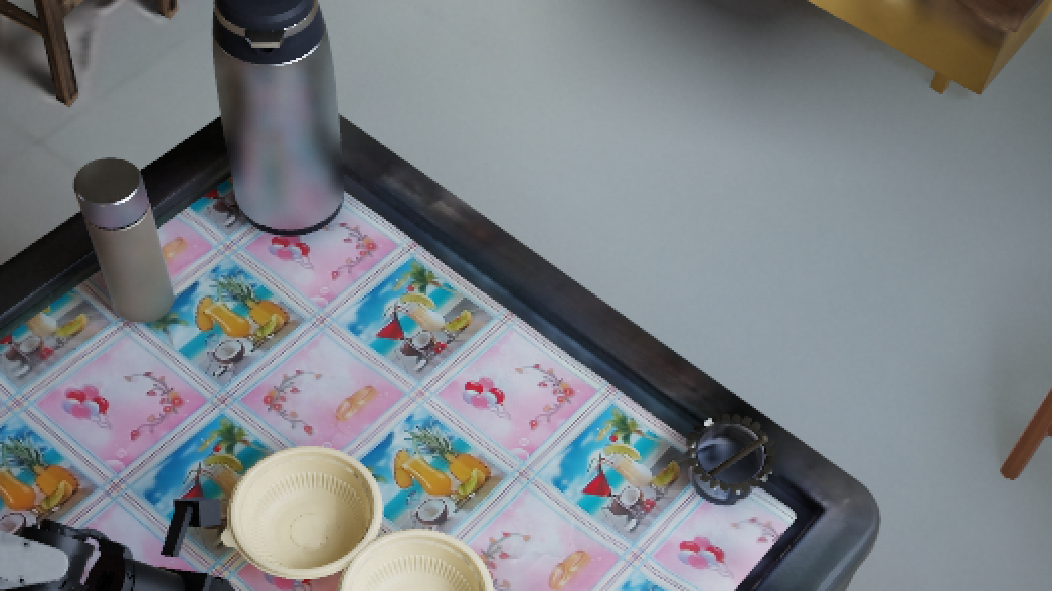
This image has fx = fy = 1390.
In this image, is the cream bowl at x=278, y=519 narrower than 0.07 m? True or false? False
